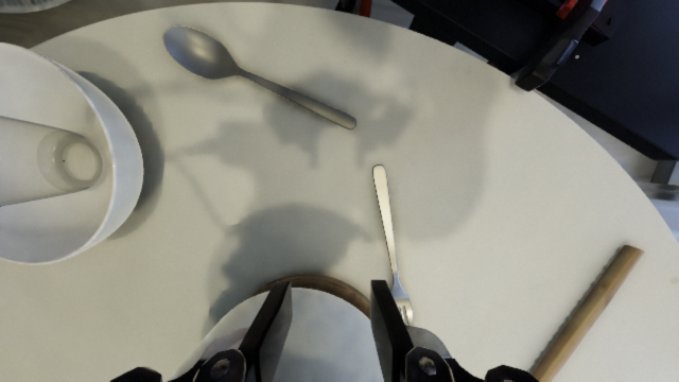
What's the depth to the silver fork at column 404, row 299? Reply in plain English.
It's 8.8 in away.
Could you estimate how far the silver spoon at column 203, row 53 is from the camera? Reply in plain English.
Estimated at 7.7 in.
How far into the scene is point column 447, row 121, counting from the camera? Reply in plain English.
Roughly 7.9 in.
depth of point column 538, row 88
Reply in plain English.
Roughly 8.6 in from the viewpoint.
In this picture, how far from the camera is point column 371, row 61? Reply in plain English.
About 7.7 in.
Using depth, how far is point column 547, row 249 from point column 569, row 107? Reply in plain English.
~6.1 in
depth of point column 569, row 107
Reply in plain English.
The camera is 8.7 in from point column 569, row 107.
Which is nearest the camera out of point column 547, row 249 and point column 553, row 42? Reply in plain English.
That would be point column 553, row 42.
